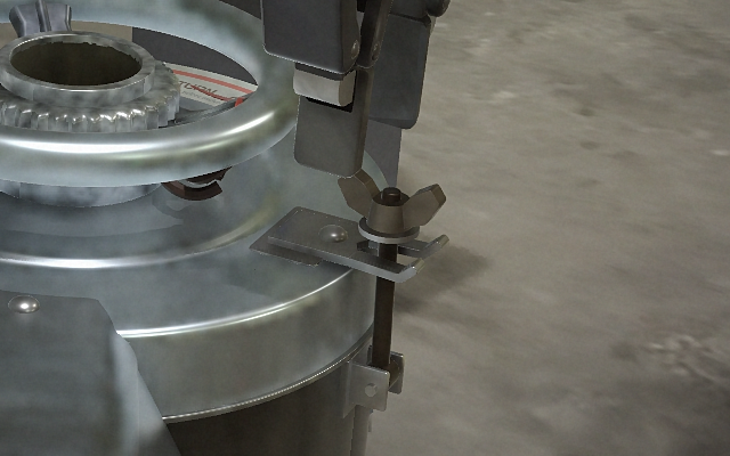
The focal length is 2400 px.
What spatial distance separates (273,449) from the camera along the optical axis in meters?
0.779

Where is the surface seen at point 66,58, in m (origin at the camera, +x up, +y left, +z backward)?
(0.058, 0.103, -0.826)

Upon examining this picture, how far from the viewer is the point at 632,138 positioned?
77.19 inches

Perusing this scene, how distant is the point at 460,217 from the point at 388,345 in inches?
39.57

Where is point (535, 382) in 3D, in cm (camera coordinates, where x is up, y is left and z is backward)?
(-10.2, -11.2, -158.3)

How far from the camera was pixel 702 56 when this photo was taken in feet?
7.021

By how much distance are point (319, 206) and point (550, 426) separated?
2.433 feet

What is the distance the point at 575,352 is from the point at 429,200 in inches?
34.31

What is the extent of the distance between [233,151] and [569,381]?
2.814 ft

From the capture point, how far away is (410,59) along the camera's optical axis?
0.777 metres

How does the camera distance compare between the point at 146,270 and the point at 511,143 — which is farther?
the point at 511,143

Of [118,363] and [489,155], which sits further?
[489,155]

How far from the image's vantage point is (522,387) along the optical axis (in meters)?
1.576

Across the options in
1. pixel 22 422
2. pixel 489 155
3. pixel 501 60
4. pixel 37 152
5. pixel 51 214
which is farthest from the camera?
pixel 501 60

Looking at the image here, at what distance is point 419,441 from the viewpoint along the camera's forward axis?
1502mm

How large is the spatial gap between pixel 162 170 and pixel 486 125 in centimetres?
122.5

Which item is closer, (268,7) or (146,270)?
(268,7)

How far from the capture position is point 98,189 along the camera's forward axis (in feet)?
2.594

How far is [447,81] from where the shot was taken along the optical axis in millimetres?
2035

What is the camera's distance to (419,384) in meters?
1.567

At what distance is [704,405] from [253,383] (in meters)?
0.860

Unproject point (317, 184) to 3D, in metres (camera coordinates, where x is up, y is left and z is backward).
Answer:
(0.015, 0.016, -0.832)

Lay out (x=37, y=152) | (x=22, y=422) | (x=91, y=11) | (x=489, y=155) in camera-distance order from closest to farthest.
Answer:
(x=22, y=422)
(x=37, y=152)
(x=91, y=11)
(x=489, y=155)
